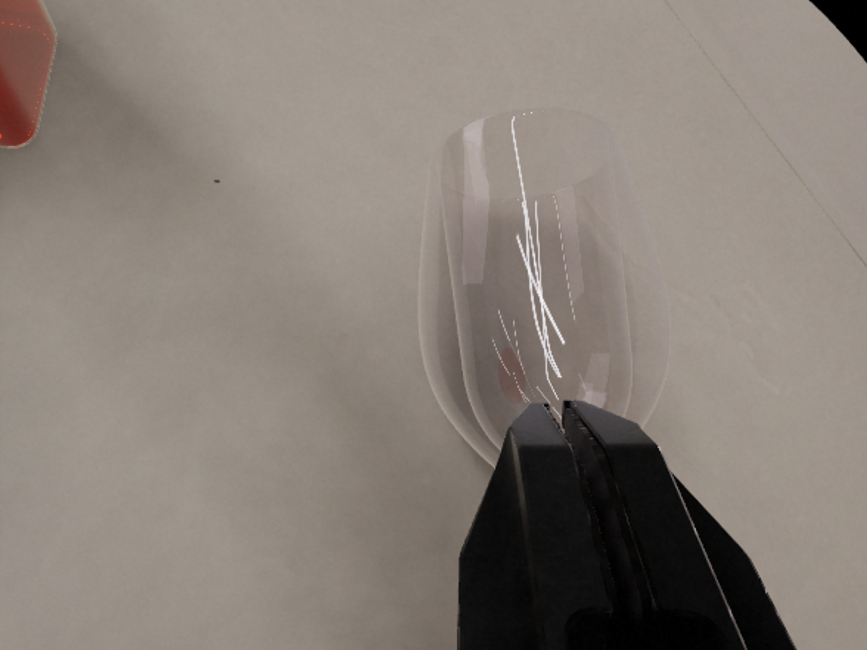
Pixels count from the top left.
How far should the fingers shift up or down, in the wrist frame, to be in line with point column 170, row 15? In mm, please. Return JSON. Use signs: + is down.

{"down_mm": -69}

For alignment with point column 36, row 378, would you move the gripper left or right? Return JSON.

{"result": "left"}

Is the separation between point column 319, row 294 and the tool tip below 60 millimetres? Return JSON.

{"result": false}

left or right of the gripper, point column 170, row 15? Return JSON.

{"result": "left"}

